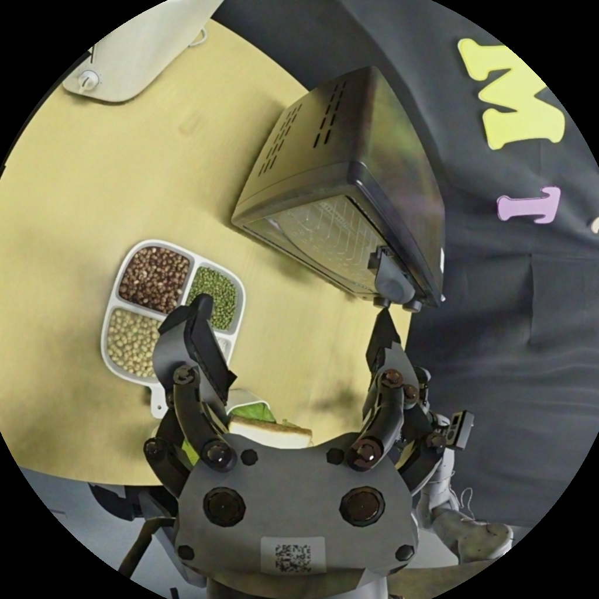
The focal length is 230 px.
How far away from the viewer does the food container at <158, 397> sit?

20.3cm from the camera.

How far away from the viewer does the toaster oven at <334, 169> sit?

14.7cm from the camera.

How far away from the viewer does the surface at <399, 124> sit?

20.0cm from the camera.

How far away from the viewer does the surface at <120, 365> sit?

18.5cm from the camera.

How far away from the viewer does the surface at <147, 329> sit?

20.6cm from the camera.

